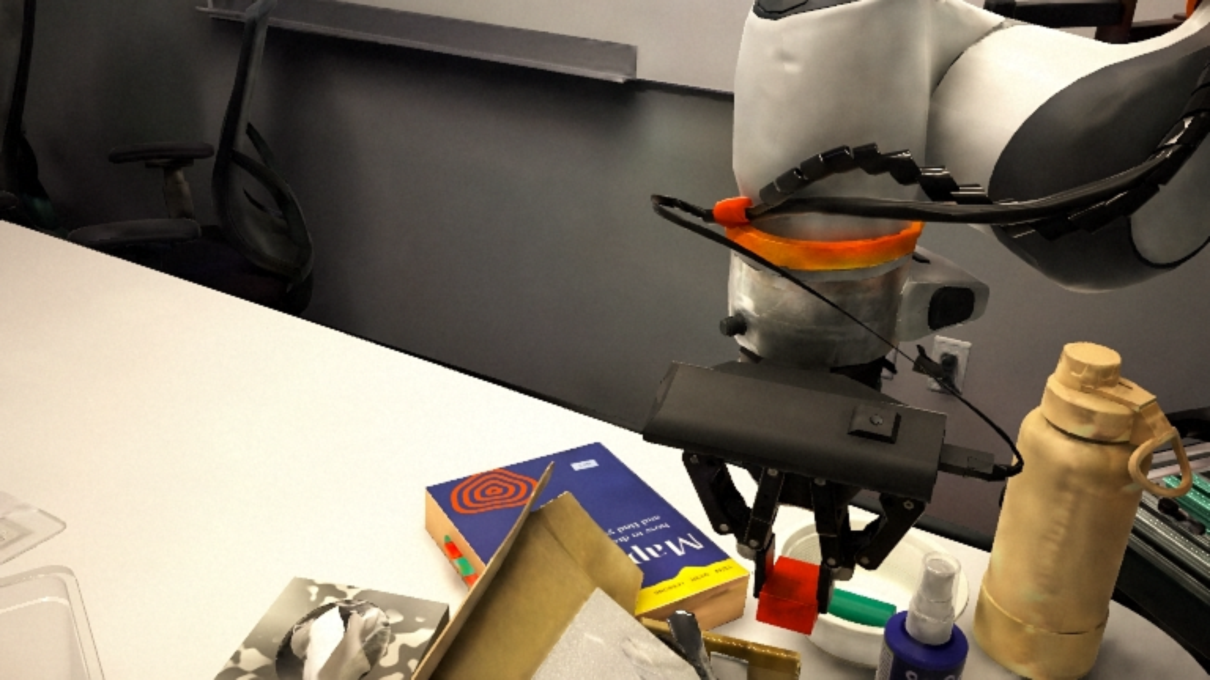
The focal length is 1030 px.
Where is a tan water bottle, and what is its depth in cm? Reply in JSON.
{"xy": [1034, 576], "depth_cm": 77.5}
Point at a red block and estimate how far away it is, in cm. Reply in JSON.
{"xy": [785, 597], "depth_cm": 59.9}
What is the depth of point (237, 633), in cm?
82.6
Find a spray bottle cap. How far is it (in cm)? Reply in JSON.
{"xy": [928, 595], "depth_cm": 61.9}
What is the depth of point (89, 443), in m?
1.08
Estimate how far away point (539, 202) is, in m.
2.44
